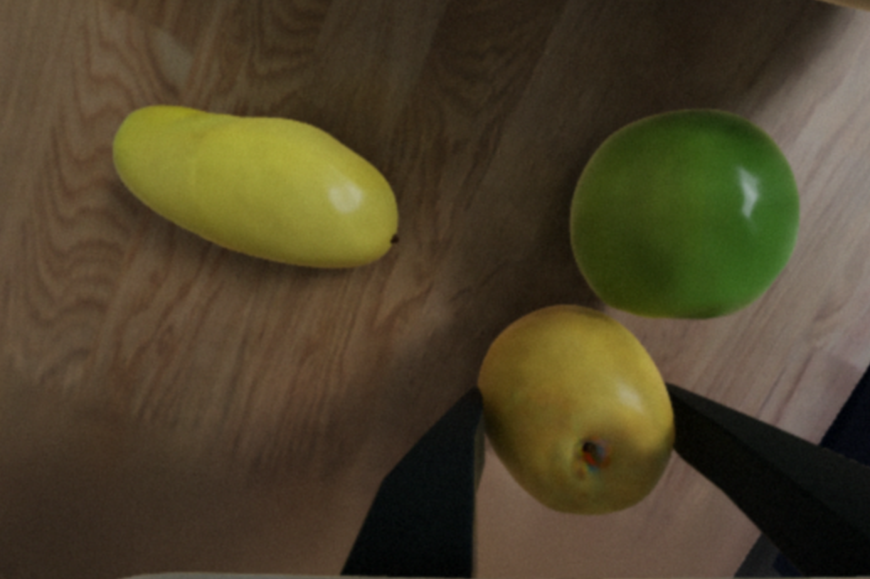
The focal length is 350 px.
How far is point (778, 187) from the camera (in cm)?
10.7
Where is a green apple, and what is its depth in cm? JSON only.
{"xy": [695, 249], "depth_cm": 10.8}
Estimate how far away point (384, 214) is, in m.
0.147
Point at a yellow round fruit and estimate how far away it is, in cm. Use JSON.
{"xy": [569, 408], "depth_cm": 10.9}
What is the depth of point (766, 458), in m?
0.089
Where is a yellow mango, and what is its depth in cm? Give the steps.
Location: (174, 162)
Edges: (245, 254), (268, 117)
Size in pixels = √((268 - 245)² + (254 - 117)²) = 139 px
Real size ≈ 5.5 cm
Distance = focal length × real size / size in pixels = 350 × 5.5 / 139 = 13.8 cm
